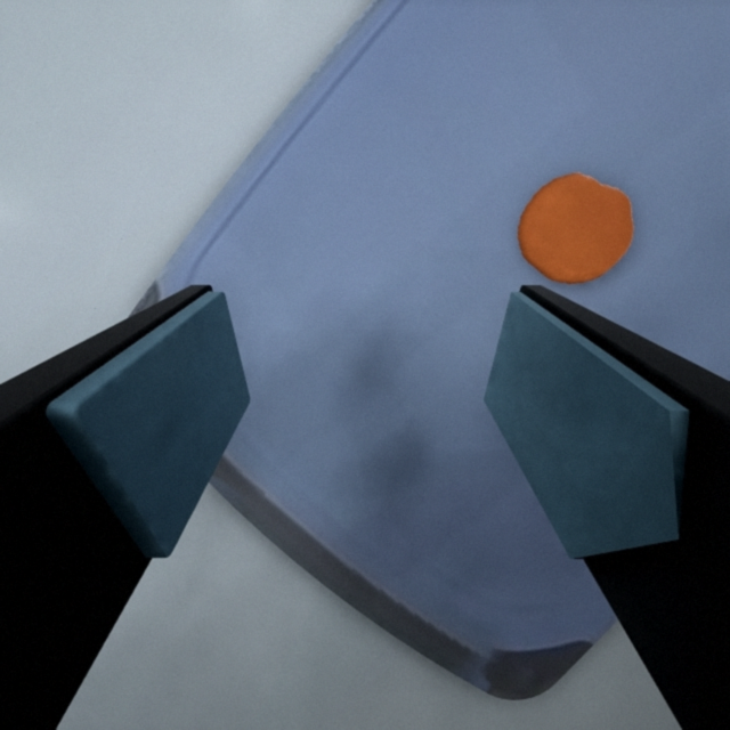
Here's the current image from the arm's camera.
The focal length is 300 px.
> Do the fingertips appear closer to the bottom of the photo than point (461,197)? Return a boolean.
true
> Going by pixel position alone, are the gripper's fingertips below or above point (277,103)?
below
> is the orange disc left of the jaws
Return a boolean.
false
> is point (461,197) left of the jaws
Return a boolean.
false
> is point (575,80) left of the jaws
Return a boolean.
false
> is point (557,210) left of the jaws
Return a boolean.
false
